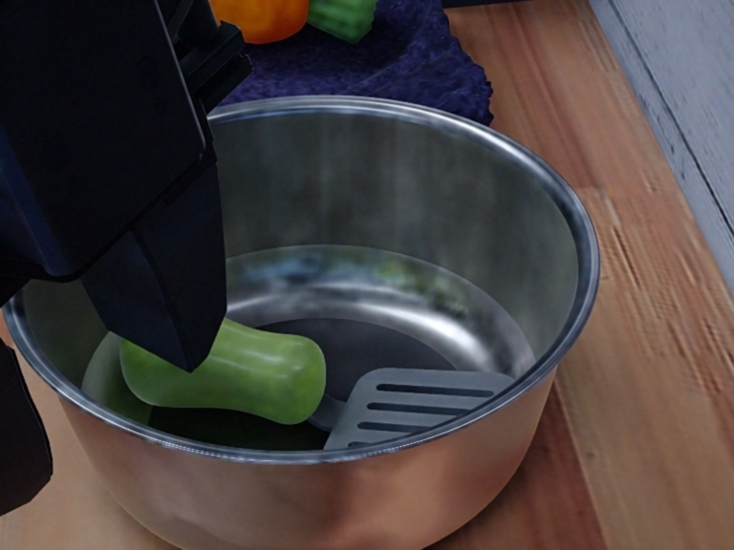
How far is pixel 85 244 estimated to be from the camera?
0.603 ft

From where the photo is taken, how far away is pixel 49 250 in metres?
0.181

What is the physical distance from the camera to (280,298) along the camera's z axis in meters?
0.355

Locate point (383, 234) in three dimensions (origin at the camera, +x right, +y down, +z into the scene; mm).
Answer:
(4, -9, 349)

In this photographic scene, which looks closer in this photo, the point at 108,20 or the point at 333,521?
the point at 108,20

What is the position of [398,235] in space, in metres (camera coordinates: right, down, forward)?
(0.007, -0.009, 0.348)

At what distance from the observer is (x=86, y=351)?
0.322m

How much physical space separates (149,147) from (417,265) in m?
0.167

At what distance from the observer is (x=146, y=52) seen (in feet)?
0.593

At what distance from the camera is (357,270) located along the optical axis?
0.355m

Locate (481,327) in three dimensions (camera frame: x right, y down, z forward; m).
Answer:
(0.026, 0.012, 0.340)

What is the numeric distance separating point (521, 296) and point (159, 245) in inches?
4.49

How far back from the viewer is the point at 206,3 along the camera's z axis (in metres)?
0.236

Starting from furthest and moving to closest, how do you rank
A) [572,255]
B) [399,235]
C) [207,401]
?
[399,235], [207,401], [572,255]

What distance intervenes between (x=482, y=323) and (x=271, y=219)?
5.5cm

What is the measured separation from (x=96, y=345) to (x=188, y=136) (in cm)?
14.2

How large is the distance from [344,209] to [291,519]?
0.101 meters

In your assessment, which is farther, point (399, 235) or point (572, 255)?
point (399, 235)

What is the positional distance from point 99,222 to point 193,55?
0.060 meters

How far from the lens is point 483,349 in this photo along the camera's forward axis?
33.8cm

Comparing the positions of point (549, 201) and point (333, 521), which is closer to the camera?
point (333, 521)

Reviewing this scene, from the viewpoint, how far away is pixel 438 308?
0.348 m

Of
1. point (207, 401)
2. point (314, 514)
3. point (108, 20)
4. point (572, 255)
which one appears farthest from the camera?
point (207, 401)
